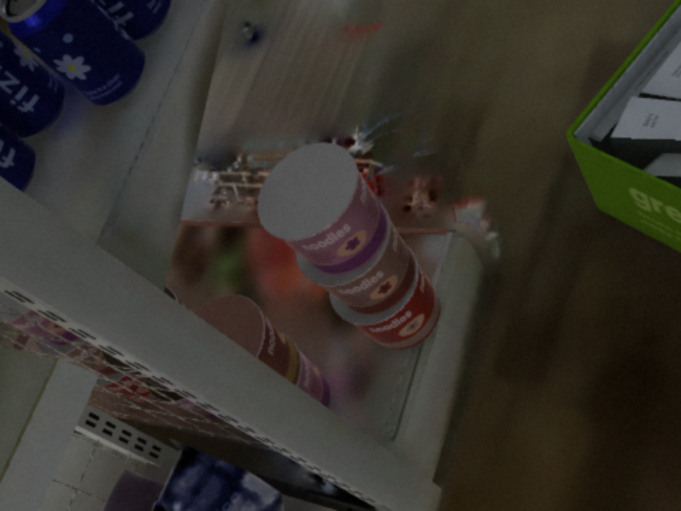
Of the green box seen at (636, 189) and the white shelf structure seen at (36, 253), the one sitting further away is the green box.
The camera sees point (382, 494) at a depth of 1041 mm.
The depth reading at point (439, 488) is 1168 mm.
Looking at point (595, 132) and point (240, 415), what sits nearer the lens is point (240, 415).
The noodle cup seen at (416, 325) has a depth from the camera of 1097 mm.
